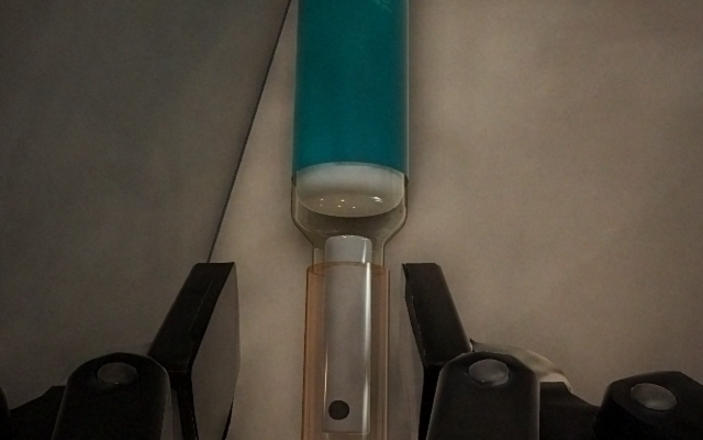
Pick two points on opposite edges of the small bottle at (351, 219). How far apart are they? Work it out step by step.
Physical size ≈ 2.2 cm
Endpoints: (292, 219), (406, 219)
Apparent size = 406 − 292 = 114 px
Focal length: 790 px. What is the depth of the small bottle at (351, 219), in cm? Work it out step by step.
Distance from the camera = focal length × physical size ÷ apparent size = 790 × 2.2 ÷ 114 = 15.2 cm
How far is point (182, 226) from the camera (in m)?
0.163
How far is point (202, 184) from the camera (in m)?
0.167
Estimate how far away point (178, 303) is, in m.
0.121
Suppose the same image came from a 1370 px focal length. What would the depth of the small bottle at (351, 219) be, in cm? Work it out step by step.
Distance from the camera = focal length × physical size ÷ apparent size = 1370 × 2.2 ÷ 114 = 26.4 cm
